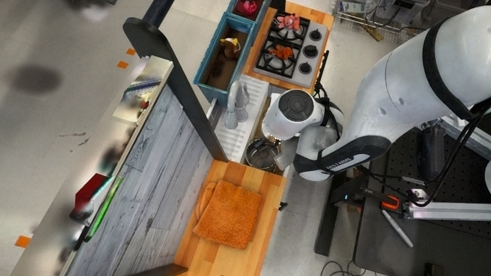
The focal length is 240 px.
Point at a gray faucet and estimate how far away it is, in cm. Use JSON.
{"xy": [233, 120], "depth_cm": 65.0}
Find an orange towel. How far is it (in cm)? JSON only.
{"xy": [233, 228], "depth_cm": 70.2}
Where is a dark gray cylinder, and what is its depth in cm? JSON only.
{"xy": [428, 160], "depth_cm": 62.8}
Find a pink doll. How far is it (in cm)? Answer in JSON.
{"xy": [291, 20], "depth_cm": 88.2}
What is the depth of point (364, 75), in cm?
162.3
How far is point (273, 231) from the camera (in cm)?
129.4
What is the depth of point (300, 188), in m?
1.372
